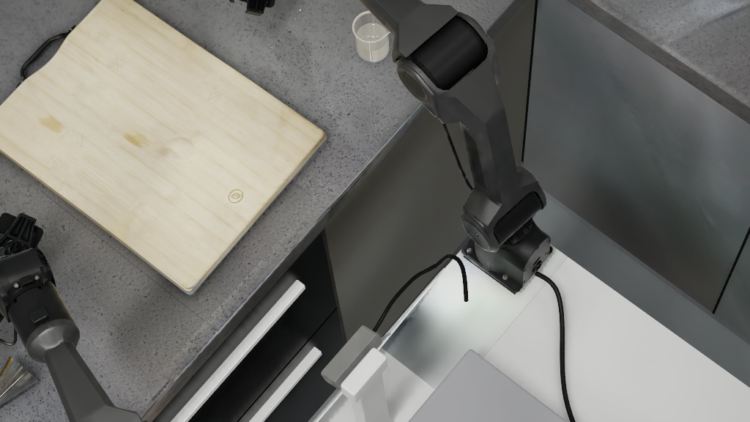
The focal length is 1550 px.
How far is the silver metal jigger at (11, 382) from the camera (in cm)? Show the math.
True size ≈ 3.7 cm
Edge pixels: (2, 367), (18, 393)
Size in pixels = √((18 - 2)² + (393 - 367)²) = 31 px
Distance from the camera = focal length · true size / size in pixels = 1550 · 3.7 / 31 = 185.0 cm
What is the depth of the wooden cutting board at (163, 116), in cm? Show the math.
True size ≈ 27.6 cm
Edge pixels: (87, 217), (211, 54)
Size in pixels = √((211 - 87)² + (217 - 54)²) = 205 px
Distance from the camera = focal length · true size / size in pixels = 1550 · 27.6 / 205 = 208.7 cm
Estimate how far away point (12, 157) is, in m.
2.028
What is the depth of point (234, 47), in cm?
210.0
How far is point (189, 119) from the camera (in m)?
2.037
